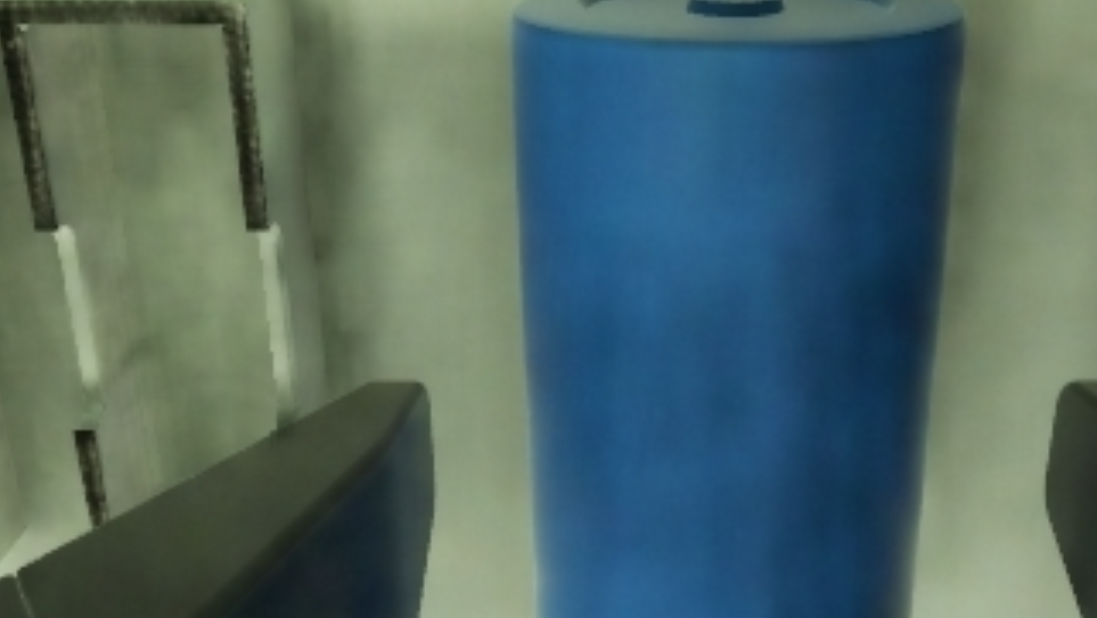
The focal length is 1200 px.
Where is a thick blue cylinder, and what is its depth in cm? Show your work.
Location: (774, 513)
Edges: (526, 385), (932, 385)
Size in the image = 932 − 526 = 406 px
Real size ≈ 3.0 cm
Depth = focal length × real size / size in the image = 1200 × 3.0 / 406 = 8.9 cm
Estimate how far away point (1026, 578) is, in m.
0.12
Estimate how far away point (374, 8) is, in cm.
10.3
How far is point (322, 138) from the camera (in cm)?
10.7
